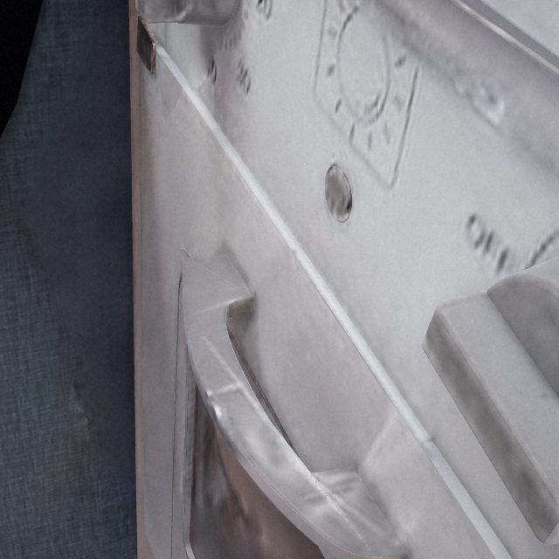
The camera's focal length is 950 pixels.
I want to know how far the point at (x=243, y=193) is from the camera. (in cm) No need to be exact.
28 centimetres.
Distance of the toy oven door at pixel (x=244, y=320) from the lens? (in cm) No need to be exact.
30 centimetres.
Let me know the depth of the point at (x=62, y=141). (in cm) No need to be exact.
50 centimetres.
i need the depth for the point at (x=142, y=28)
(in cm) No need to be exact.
35 centimetres.
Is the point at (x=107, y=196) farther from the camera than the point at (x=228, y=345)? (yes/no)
Yes.
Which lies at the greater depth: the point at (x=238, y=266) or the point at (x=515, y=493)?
The point at (x=238, y=266).
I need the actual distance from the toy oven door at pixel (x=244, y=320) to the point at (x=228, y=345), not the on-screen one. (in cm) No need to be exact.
3 centimetres.
